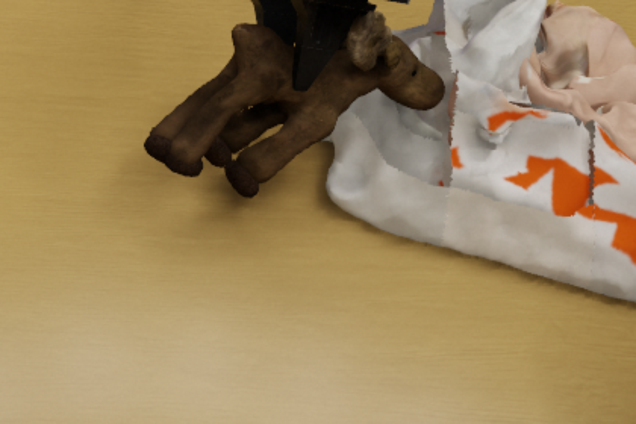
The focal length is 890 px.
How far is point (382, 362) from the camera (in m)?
0.568
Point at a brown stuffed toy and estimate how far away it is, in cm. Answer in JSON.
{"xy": [261, 64], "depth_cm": 62.5}
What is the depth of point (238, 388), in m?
0.546
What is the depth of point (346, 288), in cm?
61.5
